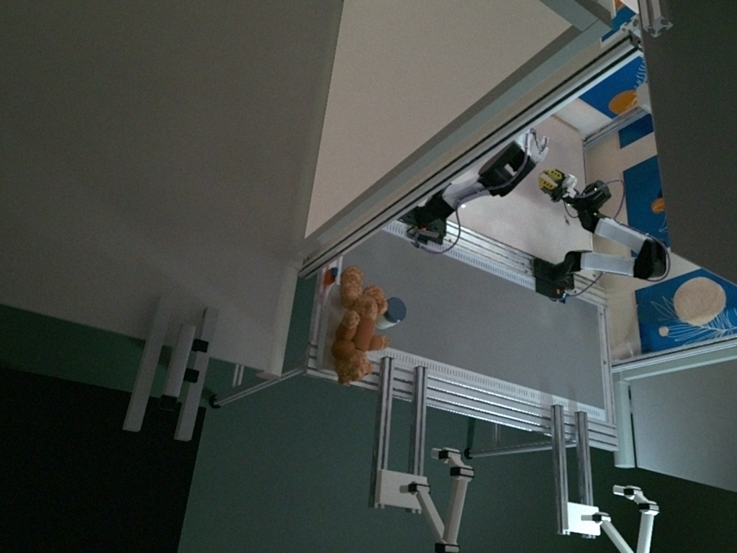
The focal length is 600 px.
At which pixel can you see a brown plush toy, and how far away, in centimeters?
(352,348), 146.4 centimeters

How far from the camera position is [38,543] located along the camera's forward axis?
4.001 feet

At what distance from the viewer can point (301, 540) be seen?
218.7cm

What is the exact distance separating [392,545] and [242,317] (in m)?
1.378

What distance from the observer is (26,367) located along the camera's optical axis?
188.5 cm

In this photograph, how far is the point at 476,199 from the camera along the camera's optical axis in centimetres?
211.4

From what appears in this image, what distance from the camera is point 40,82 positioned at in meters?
1.399

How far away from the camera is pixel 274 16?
1865mm

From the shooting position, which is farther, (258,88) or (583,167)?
(583,167)

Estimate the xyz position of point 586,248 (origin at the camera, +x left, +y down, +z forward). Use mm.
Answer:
(-870, -114, 2382)

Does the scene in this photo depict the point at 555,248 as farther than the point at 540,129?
No

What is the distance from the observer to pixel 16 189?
129.6 centimetres

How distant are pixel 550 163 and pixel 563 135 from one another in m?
0.204

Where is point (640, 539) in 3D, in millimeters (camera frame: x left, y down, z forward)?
(-749, 726, 1644)

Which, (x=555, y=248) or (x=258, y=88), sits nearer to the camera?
(x=258, y=88)

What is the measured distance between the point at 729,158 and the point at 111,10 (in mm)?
1479

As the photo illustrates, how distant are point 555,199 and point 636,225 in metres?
0.502

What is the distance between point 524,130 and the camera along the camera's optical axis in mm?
1052
